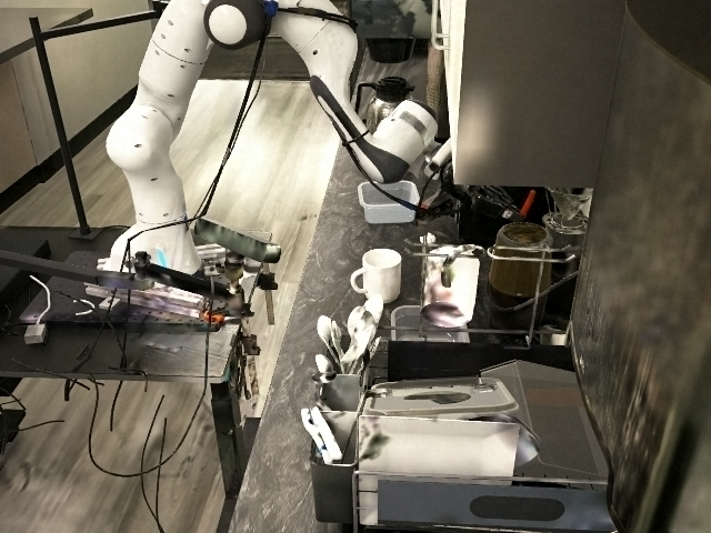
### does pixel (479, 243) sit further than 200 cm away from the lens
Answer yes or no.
No.

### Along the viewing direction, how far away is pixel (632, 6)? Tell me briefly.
Around 60.5 cm.

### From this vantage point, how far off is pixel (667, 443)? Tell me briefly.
Somewhere near 49.7 cm.

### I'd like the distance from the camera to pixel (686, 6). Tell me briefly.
Close to 60.2 cm.

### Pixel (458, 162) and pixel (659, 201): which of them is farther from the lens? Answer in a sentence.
Pixel (458, 162) is more distant.

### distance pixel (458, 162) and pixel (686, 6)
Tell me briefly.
Around 30.0 cm.

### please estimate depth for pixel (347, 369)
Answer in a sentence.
The camera is 107.6 cm from pixel (347, 369).

